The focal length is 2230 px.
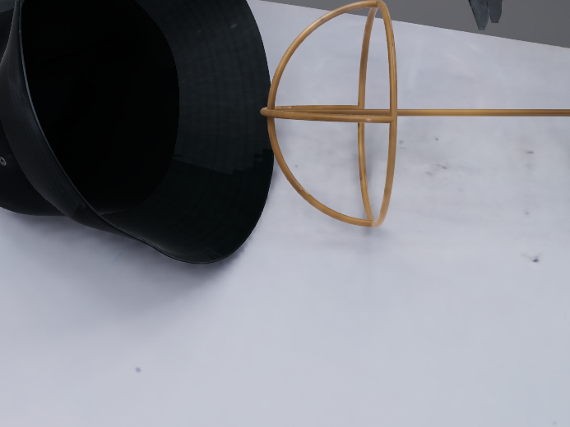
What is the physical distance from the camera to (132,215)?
1593mm

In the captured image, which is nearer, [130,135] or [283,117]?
[283,117]

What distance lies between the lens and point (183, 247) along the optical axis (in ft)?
5.18

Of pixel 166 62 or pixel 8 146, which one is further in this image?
pixel 166 62

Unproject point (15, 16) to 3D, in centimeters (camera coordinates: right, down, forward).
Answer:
(-17.7, -13.0, 146.5)

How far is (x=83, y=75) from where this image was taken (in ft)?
5.54

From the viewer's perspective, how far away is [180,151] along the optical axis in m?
1.66

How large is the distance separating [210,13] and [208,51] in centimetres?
2.9

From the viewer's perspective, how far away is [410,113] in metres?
1.61

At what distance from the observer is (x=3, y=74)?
1491mm

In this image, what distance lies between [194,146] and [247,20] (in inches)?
4.37

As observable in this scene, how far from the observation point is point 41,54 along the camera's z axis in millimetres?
1660

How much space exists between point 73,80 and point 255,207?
174 millimetres

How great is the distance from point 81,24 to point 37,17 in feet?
0.11

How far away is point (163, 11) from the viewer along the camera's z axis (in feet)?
5.47

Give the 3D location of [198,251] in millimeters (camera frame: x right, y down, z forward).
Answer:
(-61, 27, 1584)

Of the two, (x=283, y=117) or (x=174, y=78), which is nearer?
(x=283, y=117)

